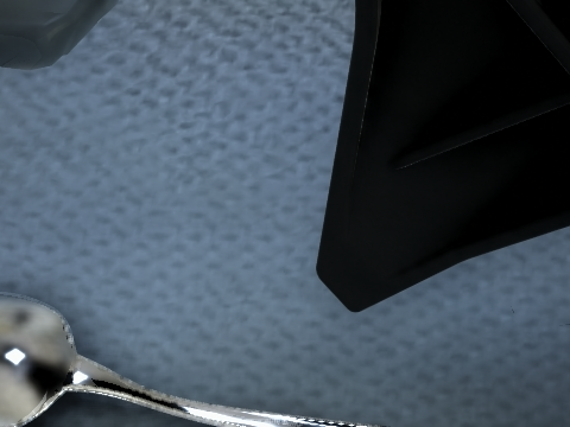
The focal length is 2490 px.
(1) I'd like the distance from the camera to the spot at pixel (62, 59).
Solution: 56.3 cm.
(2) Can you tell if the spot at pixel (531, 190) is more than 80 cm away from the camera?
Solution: Nope.
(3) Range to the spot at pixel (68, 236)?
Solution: 53.5 cm.
